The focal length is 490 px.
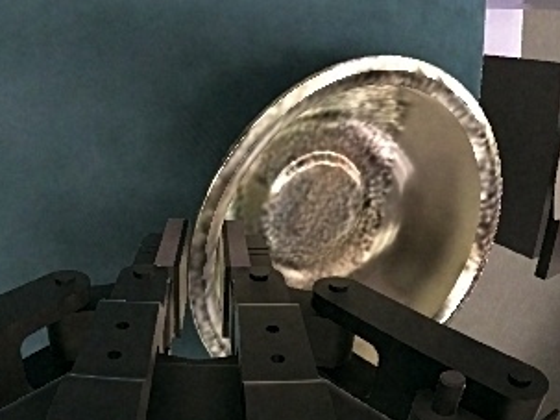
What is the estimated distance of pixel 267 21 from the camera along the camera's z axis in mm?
174

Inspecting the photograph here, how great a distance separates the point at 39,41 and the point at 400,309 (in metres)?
0.132

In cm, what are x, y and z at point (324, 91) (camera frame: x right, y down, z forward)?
(1.3, -3.4, 14.1)

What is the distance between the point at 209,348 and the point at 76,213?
2.59 inches

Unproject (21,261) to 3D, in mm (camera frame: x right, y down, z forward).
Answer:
(-91, 21, 159)

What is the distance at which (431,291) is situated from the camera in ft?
0.689

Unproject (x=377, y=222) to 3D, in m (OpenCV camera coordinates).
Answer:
(0.044, 0.006, 0.219)

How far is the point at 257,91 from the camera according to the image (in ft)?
0.597

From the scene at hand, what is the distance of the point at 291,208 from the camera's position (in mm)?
198

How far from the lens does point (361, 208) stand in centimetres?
21.4

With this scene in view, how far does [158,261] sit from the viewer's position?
12.3cm

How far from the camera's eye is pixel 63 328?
104 mm

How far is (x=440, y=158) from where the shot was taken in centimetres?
19.8

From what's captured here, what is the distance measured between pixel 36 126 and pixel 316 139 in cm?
10.5

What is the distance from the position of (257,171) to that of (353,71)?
59 mm

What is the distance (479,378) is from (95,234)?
0.446 feet

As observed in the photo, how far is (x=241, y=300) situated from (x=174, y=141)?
3.32 inches

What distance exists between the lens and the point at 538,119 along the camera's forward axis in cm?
31.3
